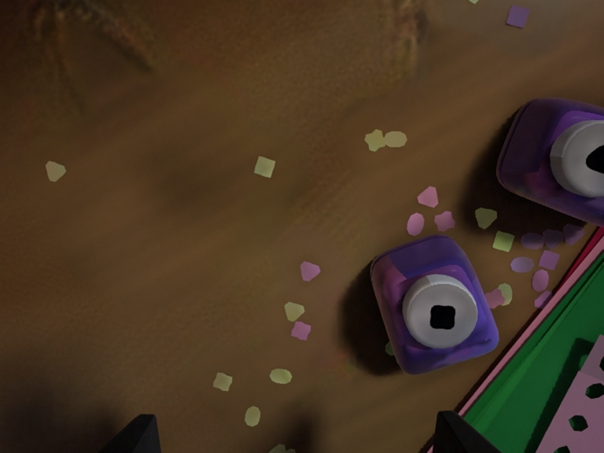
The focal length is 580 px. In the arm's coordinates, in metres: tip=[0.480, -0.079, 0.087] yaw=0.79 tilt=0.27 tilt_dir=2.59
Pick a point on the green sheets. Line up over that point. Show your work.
Green sheets: pixel (557, 317)
Where the gripper would land: (307, 330)
Offset right in the picture ≈ 0.066 m
Offset up in the picture ≈ 0.006 m
Picture right, in the arm's axes = (cos(yaw), sin(yaw)) = (cos(0.79), sin(0.79)) = (0.704, 0.710)
Picture up, in the arm's axes = (-sin(yaw), cos(yaw)) = (-0.710, 0.704)
Move = offset right × picture right + offset up × picture up = 0.066 × (0.704, 0.710) + 0.006 × (-0.710, 0.704) = (0.042, 0.051) m
Target = tip + move = (0.480, -0.079) + (0.042, 0.051) = (0.522, -0.028) m
Distance to move = √(0.042² + 0.051²) = 0.066 m
Already lined up (within 0.02 m)? 0.066 ≥ 0.02, so no
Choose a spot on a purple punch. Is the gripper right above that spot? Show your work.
Purple punch: pixel (452, 311)
Where the gripper would land: (307, 330)
Offset right in the picture ≈ 0.033 m
Offset up in the picture ≈ 0.017 m
Picture right, in the arm's axes = (cos(yaw), sin(yaw)) = (cos(0.79), sin(0.79)) = (0.704, 0.710)
Picture up, in the arm's axes = (-sin(yaw), cos(yaw)) = (-0.710, 0.704)
Move = offset right × picture right + offset up × picture up = 0.033 × (0.704, 0.710) + 0.017 × (-0.710, 0.704) = (0.011, 0.035) m
Target = tip + move = (0.480, -0.079) + (0.011, 0.035) = (0.491, -0.044) m
Distance to move = √(0.011² + 0.035²) = 0.037 m
Lined up (within 0.02 m)? 0.037 ≥ 0.02, so no
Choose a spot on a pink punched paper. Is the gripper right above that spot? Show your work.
Pink punched paper: pixel (598, 349)
Where the gripper would land: (307, 330)
Offset right in the picture ≈ 0.074 m
Offset up in the picture ≈ 0.001 m
Picture right, in the arm's axes = (cos(yaw), sin(yaw)) = (cos(0.79), sin(0.79)) = (0.704, 0.710)
Picture up, in the arm's axes = (-sin(yaw), cos(yaw)) = (-0.710, 0.704)
Move = offset right × picture right + offset up × picture up = 0.074 × (0.704, 0.710) + 0.001 × (-0.710, 0.704) = (0.051, 0.053) m
Target = tip + move = (0.480, -0.079) + (0.051, 0.053) = (0.531, -0.026) m
Distance to move = √(0.051² + 0.053²) = 0.074 m
Lined up (within 0.02 m)? 0.074 ≥ 0.02, so no
